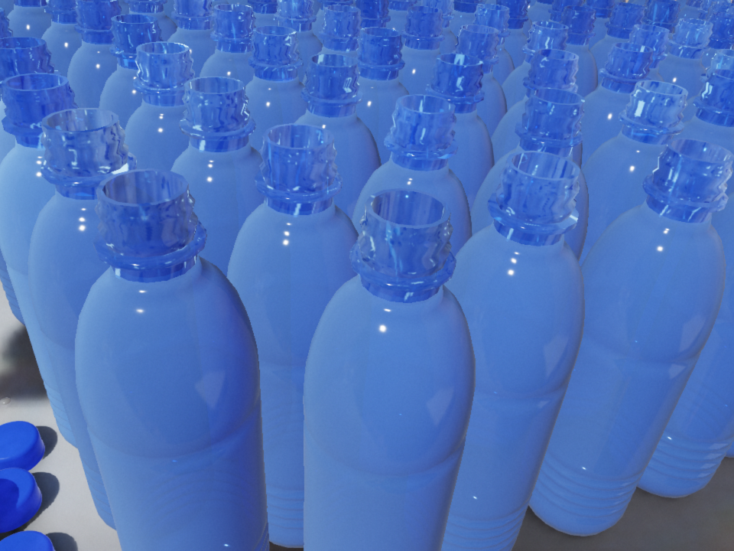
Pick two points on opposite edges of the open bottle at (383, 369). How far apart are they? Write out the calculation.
Actual size ≈ 5.3 cm
Endpoints: (305, 369), (475, 369)
Size in the image = 475 − 305 = 170 px
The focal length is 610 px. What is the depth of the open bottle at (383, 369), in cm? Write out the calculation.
Depth = focal length × actual size ÷ size in the image = 610 × 5.3 ÷ 170 = 19.0 cm
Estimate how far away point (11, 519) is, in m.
0.30
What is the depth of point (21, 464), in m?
0.33
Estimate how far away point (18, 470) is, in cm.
31.0
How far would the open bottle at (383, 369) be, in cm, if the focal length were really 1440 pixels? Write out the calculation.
Depth = focal length × actual size ÷ size in the image = 1440 × 5.3 ÷ 170 = 44.9 cm
